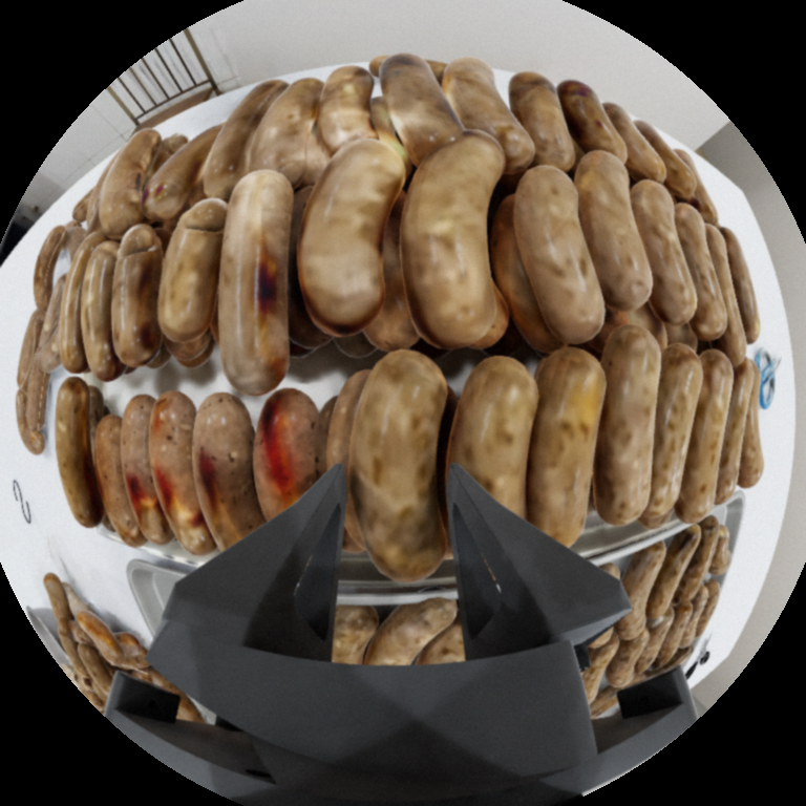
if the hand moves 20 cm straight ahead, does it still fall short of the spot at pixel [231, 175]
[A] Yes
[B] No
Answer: [B]
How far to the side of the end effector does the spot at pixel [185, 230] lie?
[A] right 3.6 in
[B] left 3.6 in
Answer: [B]
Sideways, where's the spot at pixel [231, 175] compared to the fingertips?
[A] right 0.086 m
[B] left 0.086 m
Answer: [B]
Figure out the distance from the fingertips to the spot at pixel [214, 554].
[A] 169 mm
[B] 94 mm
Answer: [A]
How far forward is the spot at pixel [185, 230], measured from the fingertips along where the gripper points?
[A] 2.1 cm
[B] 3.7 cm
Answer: [B]
